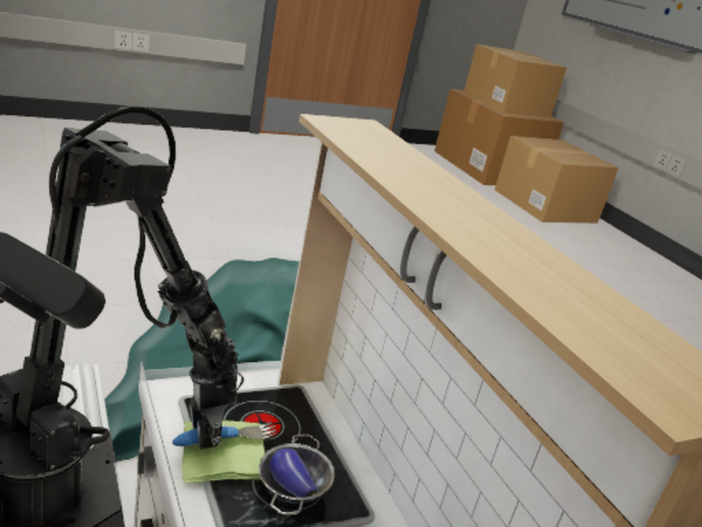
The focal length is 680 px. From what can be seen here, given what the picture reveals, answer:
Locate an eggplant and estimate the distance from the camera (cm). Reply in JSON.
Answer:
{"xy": [291, 479], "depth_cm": 82.9}

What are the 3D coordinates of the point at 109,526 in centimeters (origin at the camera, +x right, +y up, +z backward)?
(-24.6, -26.7, -69.3)

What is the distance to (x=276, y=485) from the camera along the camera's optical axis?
85.3cm

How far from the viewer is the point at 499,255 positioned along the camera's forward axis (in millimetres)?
570

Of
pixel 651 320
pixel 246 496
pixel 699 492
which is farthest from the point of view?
pixel 246 496

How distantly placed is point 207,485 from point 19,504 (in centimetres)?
23.4

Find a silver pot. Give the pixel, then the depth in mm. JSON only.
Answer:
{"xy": [311, 461], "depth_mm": 883}

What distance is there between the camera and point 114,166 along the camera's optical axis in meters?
0.561

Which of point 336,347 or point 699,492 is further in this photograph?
point 336,347

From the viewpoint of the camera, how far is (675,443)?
377 mm

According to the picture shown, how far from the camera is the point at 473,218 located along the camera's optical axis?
63.9cm

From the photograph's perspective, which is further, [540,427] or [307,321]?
[307,321]

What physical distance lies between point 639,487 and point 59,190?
0.503 meters

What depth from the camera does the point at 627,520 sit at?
45.6 cm

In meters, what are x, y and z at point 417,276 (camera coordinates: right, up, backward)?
(0.067, -0.013, -0.691)

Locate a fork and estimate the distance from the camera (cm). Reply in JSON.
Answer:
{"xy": [255, 430], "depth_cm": 91.2}

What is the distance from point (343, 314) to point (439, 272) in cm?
37.1

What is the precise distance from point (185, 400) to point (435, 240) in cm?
53.4

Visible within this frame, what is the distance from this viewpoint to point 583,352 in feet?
1.470

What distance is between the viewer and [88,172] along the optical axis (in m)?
0.574
